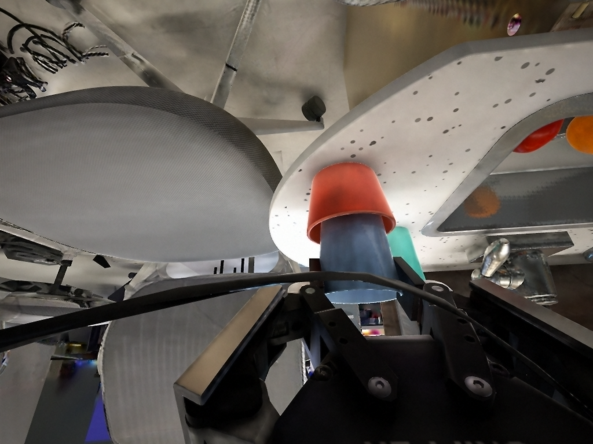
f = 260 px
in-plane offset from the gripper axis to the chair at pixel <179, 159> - Left 17.7 cm, up 5.9 cm.
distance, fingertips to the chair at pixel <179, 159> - 24.0 cm.
